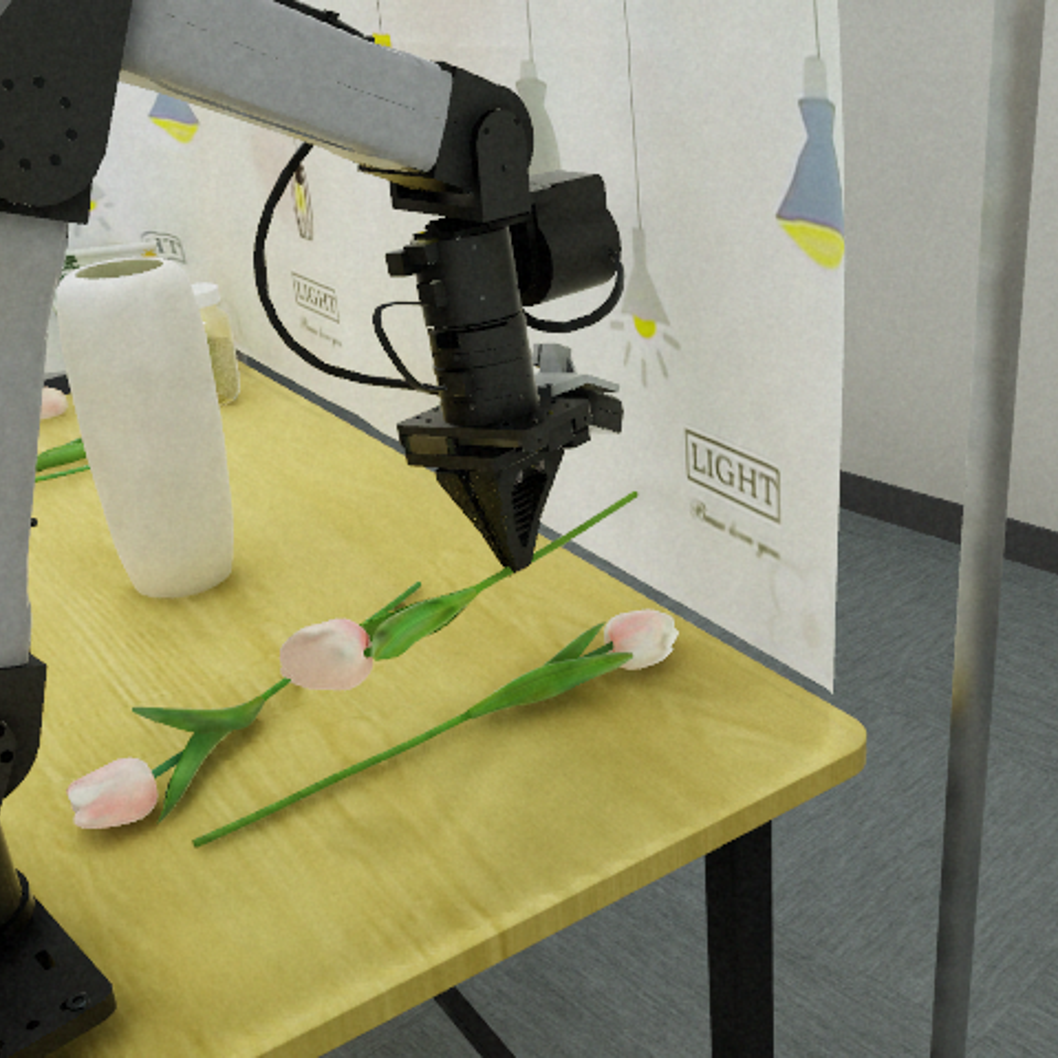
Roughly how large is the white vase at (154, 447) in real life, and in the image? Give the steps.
True size ≈ 24.7 cm
Opposite edges: (117, 260), (184, 596)
Apparent size = √((184 − 117)² + (596 − 260)²) = 343 px
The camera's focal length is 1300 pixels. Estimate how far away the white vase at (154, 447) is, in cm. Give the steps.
Depth = focal length × true size ÷ apparent size = 1300 × 24.7 ÷ 343 = 93.6 cm
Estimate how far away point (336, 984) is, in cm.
59.5
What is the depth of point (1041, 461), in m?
2.42
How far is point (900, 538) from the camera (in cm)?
264.7
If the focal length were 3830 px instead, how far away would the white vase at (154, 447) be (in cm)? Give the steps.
Depth = focal length × true size ÷ apparent size = 3830 × 24.7 ÷ 343 = 275.8 cm
